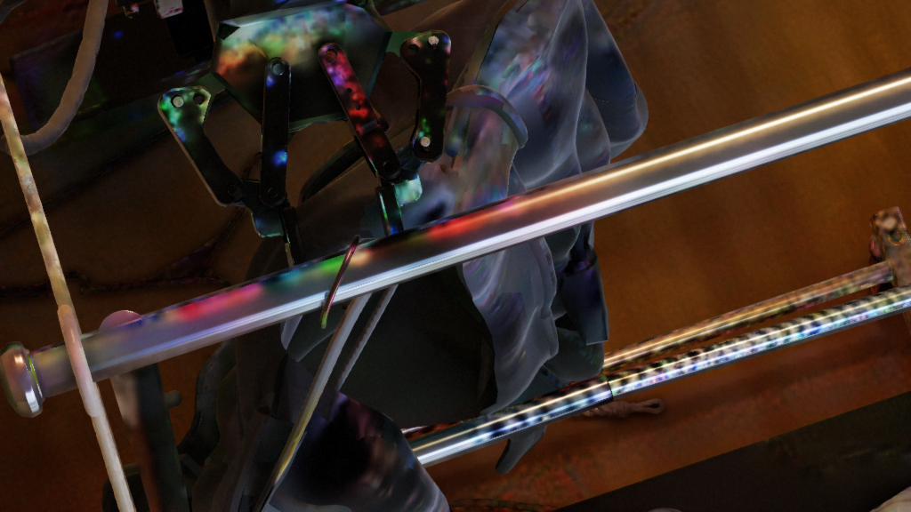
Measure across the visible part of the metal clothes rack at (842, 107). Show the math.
Actual size: about 2.2 cm
Edges: (613, 162), (628, 209)
Apparent size = sqrt((628 - 613)^2 + (209 - 162)^2) = 49 px
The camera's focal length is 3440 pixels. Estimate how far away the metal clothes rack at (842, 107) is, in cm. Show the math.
Distance from the camera = focal length * actual size / apparent size = 3440 * 2.2 / 49 = 154.4 cm
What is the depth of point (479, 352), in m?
2.534
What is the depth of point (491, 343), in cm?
230.3
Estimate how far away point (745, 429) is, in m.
3.197
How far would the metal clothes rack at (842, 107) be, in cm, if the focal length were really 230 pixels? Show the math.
Distance from the camera = focal length * actual size / apparent size = 230 * 2.2 / 49 = 10.3 cm
